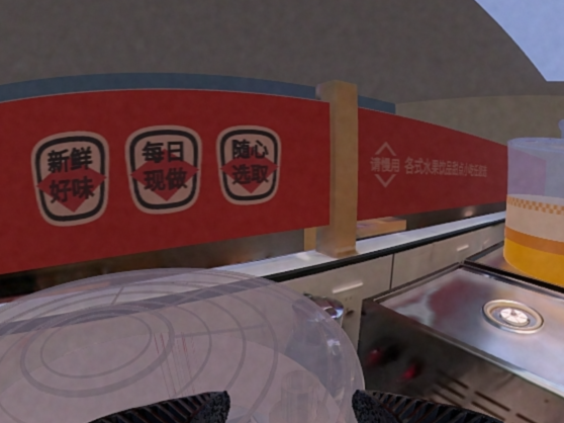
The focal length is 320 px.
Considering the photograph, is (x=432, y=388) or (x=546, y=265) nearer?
(x=432, y=388)

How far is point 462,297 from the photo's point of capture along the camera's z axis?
0.474 metres

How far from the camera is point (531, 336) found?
0.322m

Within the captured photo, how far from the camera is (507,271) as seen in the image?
21.73 inches

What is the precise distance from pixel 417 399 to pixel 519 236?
2.197ft

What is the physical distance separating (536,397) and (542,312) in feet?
0.732

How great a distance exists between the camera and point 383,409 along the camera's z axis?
0.071 meters

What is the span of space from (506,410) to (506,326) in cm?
13.3

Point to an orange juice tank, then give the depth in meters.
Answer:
[548, 216], 0.474 meters

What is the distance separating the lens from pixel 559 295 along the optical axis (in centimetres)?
41.2

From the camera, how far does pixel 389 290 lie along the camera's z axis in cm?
50.0

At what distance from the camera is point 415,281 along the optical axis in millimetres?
533

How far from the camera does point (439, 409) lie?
0.069 meters

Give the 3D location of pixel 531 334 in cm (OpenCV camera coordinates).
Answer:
(35.5, 16.5, 32.7)

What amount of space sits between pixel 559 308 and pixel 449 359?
27.6cm

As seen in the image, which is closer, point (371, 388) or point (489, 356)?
point (489, 356)

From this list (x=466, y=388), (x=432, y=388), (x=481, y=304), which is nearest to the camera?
(x=466, y=388)

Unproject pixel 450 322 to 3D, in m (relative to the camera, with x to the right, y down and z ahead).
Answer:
(0.245, 0.156, 0.395)
